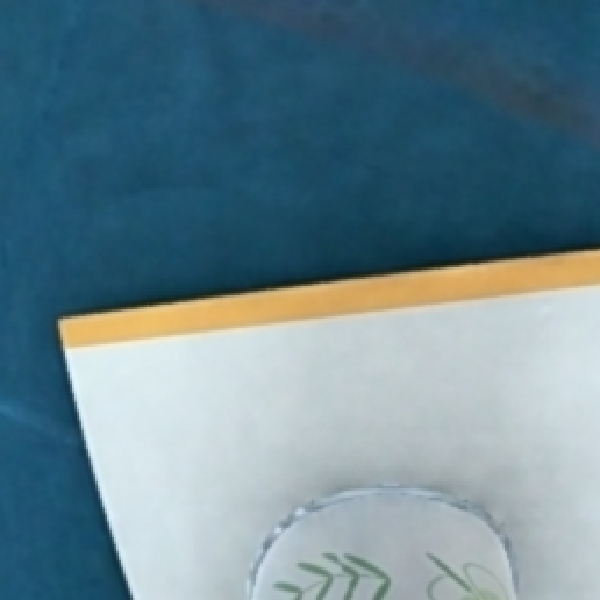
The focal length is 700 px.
What's the depth to the surface at (270, 361)? -> Roughly 20.0 cm from the viewpoint.
Next, the distance between the surface at (270, 361) and the surface at (450, 447). -> Estimated: 5.7 cm.
Say the depth of the surface at (450, 447). -> 19.5 cm.
